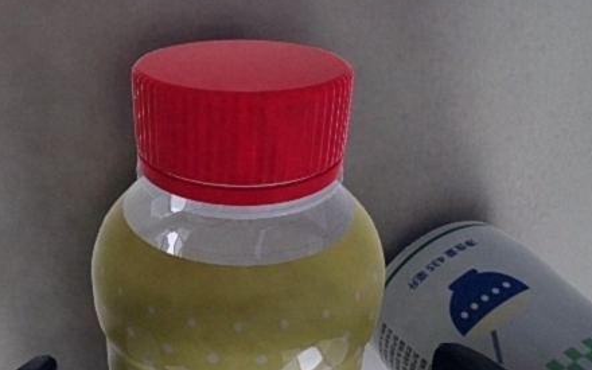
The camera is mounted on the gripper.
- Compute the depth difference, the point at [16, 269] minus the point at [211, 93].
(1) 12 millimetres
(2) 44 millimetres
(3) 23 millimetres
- 2
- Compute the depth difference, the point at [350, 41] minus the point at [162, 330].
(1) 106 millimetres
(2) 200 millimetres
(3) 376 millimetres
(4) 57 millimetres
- 4
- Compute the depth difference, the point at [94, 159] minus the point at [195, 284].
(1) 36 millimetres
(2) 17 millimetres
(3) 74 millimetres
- 1
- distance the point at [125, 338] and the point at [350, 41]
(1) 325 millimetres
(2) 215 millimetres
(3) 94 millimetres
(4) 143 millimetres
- 3
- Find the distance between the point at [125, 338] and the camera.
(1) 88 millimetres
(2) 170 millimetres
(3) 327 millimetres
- 1
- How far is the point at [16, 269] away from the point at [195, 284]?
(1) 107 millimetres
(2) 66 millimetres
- 2
